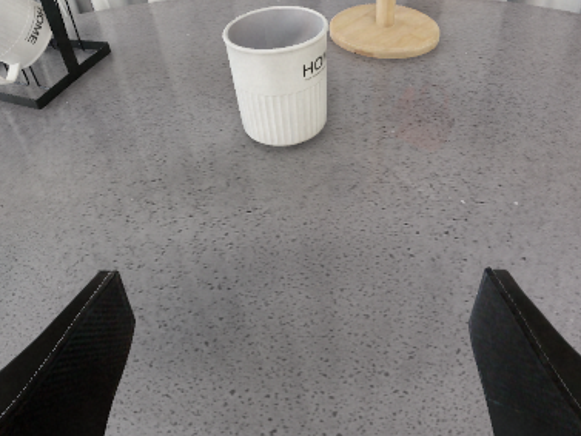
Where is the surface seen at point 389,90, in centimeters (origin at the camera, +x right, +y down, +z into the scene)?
(9.6, -12.7, 44.4)

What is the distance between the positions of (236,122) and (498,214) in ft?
0.80

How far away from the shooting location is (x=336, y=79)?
0.46m

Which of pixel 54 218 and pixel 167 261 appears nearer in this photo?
pixel 167 261

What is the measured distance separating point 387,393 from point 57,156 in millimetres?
372

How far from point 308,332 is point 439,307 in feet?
0.28

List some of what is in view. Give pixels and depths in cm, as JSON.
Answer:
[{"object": "white cup", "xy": [285, 39], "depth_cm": 39.5}, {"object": "wooden cup tree", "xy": [418, 31], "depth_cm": 50.1}]

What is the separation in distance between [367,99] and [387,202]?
13.5cm

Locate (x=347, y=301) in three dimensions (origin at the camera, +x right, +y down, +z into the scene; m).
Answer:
(0.036, 0.053, 0.294)

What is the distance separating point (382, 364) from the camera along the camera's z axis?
0.865ft

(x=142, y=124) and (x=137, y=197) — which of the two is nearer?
(x=137, y=197)

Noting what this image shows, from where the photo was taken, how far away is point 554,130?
393 mm

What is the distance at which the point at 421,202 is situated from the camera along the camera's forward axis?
1.130ft

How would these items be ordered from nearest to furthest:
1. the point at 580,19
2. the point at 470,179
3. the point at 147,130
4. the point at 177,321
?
the point at 177,321, the point at 470,179, the point at 147,130, the point at 580,19

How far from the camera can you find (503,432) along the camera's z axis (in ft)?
0.32

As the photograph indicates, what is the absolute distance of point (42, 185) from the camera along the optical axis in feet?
1.31

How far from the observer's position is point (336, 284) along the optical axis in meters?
0.30

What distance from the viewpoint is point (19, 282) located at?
12.88 inches
